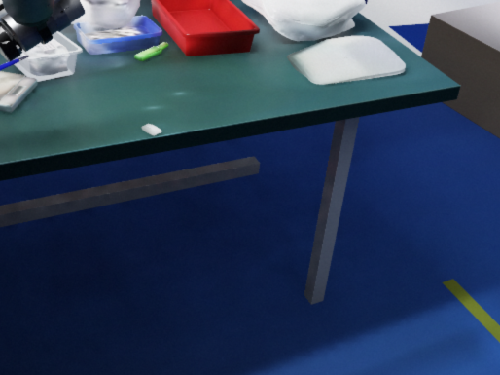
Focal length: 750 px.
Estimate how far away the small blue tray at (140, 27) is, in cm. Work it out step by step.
Actual size ≈ 17.4 cm
Edges: (76, 39), (161, 30)
Size in pixels = √((161 − 76)² + (39 − 30)²) = 85 px
Distance = focal length × actual size ÷ size in pixels = 750 × 17.4 ÷ 85 = 153.5 cm
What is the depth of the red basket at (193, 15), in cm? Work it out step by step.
Actual size ≈ 20.6 cm
Edges: (159, 23), (248, 18)
Size in pixels = √((248 − 159)² + (23 − 18)²) = 89 px
Distance = focal length × actual size ÷ size in pixels = 750 × 20.6 ÷ 89 = 173.6 cm
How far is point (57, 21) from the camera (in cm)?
109.7
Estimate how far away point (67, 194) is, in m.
2.01
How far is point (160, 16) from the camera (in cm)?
168.6
